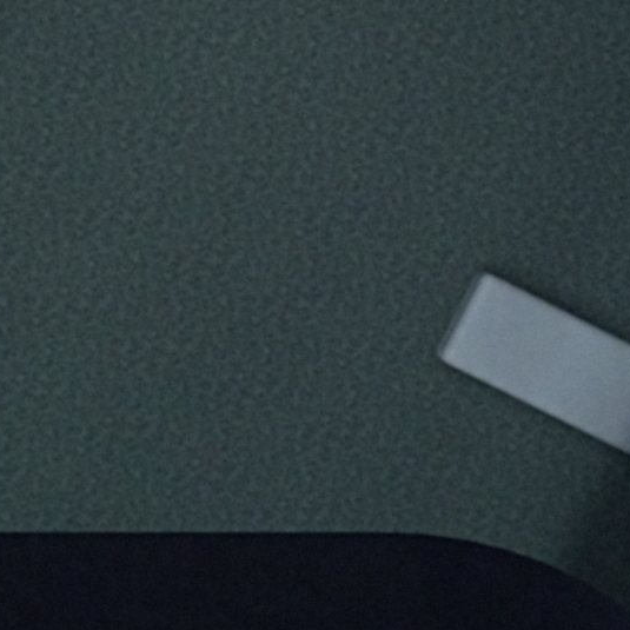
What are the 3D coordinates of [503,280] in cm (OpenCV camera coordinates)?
(12.0, -2.2, 85.1)

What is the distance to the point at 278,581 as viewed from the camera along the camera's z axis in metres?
0.02

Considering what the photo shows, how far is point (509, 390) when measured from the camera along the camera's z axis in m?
0.86

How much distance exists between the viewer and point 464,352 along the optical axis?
851 mm

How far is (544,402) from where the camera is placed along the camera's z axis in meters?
0.86

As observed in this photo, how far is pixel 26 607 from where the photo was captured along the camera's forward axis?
0.02 metres

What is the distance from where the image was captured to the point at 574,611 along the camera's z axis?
1.9 cm

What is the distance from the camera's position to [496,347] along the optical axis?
2.797 feet

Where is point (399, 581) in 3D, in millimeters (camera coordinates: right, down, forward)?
(1, 4, 19)

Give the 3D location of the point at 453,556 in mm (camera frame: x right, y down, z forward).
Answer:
(2, 4, 20)

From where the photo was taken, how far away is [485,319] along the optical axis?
84.9 cm

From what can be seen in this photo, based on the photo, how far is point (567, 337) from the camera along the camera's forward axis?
85.7cm
